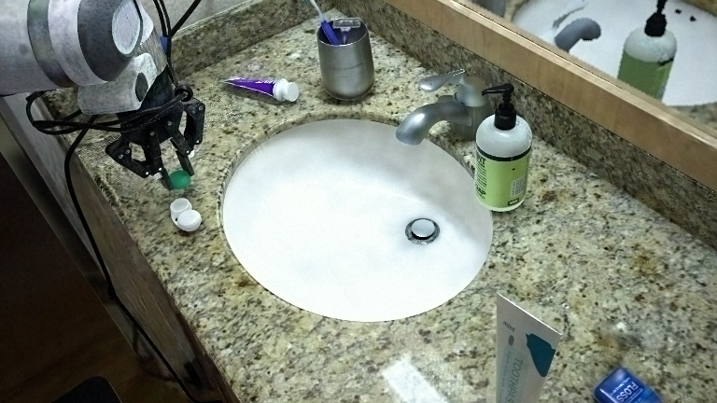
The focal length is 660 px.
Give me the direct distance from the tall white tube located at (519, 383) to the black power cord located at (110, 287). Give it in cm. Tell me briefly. ~88.9 centimetres
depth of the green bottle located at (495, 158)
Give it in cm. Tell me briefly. 78.8 centimetres, roughly.
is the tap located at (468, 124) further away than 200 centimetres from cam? no
